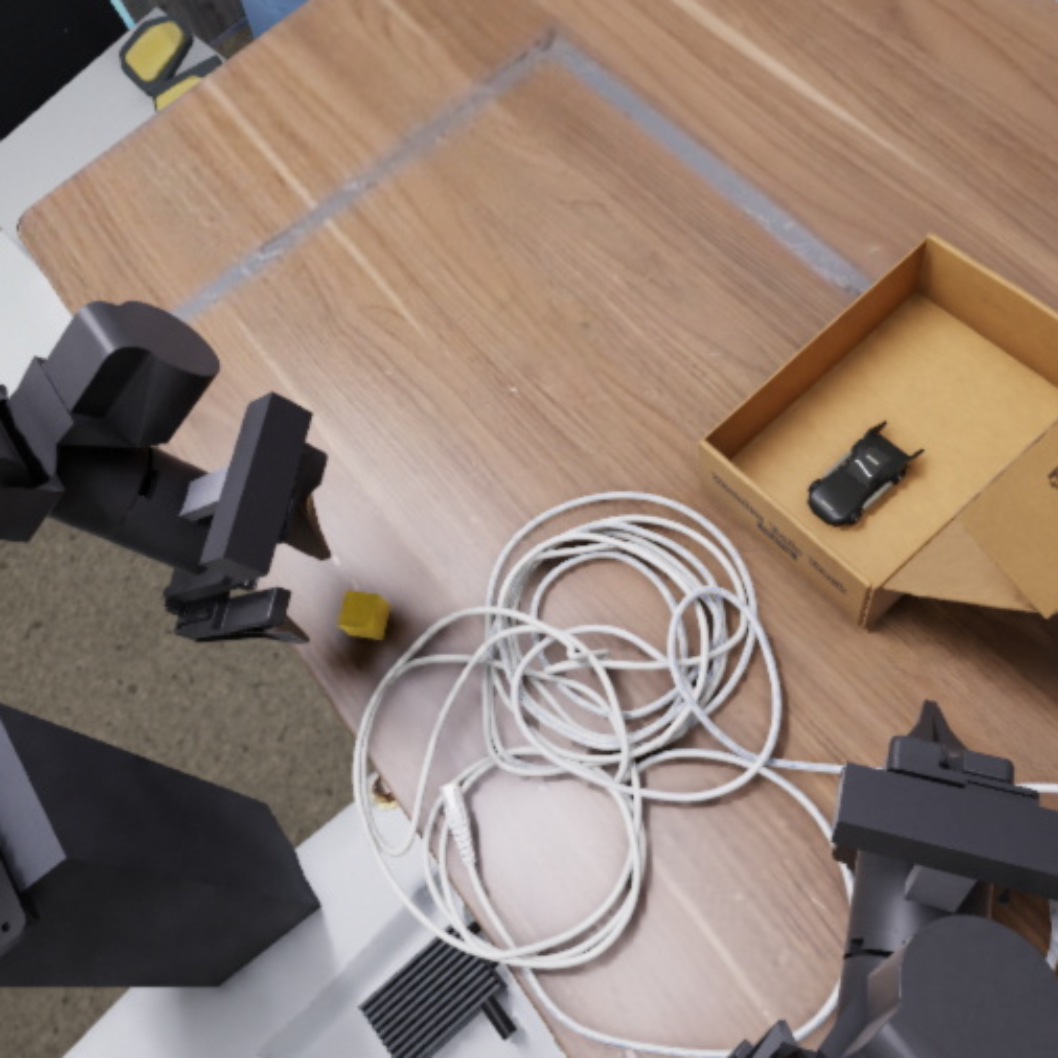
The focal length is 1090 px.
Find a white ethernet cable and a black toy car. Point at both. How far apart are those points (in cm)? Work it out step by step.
White ethernet cable: at (494, 634), depth ≈ 70.9 cm
Black toy car: at (858, 486), depth ≈ 68.2 cm
Gap in the image plane ≈ 24.7 cm
Depth gap = 70.9 − 68.2 = 2.7 cm
Distance = √(gap in the image plane² + depth gap²) = √(24.7² + 2.7²) = 24.8 cm
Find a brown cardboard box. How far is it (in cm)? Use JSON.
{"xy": [937, 360], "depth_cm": 71.3}
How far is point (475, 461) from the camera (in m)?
0.77
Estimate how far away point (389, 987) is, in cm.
111.9
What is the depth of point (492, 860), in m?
0.67
